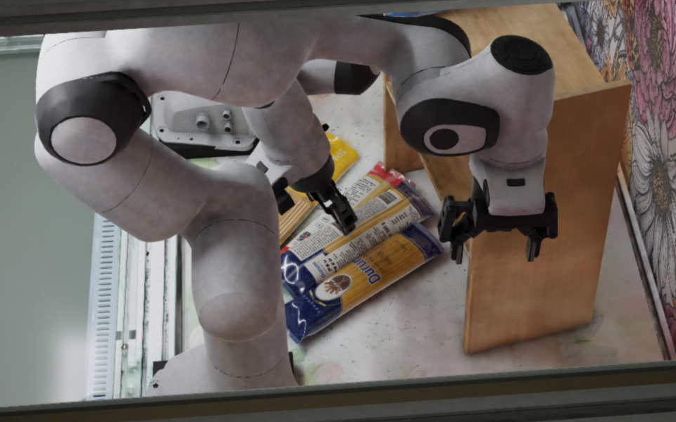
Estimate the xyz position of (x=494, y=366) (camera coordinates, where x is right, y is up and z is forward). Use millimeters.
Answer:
(229, -227, 2057)

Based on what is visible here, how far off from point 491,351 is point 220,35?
0.81m

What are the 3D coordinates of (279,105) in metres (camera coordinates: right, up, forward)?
(-0.077, 0.138, 1.839)

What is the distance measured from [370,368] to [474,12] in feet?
1.76

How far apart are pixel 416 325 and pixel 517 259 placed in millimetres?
236

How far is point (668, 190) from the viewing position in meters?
2.08

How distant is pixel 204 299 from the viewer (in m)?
1.66

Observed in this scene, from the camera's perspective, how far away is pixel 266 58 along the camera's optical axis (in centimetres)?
147.9

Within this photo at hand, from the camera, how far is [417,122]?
1.56 m

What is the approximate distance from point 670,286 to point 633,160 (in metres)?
0.27

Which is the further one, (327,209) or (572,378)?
(327,209)

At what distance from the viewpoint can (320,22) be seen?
156.9 centimetres

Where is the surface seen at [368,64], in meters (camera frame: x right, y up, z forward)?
(0.036, 0.172, 1.648)

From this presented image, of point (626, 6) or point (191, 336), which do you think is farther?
point (626, 6)

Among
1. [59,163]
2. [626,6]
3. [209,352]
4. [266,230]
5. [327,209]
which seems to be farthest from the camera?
[626,6]

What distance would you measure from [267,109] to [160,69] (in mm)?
384

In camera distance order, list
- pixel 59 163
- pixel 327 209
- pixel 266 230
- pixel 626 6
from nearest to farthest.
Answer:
pixel 59 163, pixel 266 230, pixel 327 209, pixel 626 6

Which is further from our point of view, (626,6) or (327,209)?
(626,6)

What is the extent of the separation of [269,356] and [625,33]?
86.5cm

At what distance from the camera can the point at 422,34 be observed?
1621 millimetres

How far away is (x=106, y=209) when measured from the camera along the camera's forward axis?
5.272 feet

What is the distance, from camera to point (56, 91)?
1.45 m

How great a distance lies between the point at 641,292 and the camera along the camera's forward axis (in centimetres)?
214.6
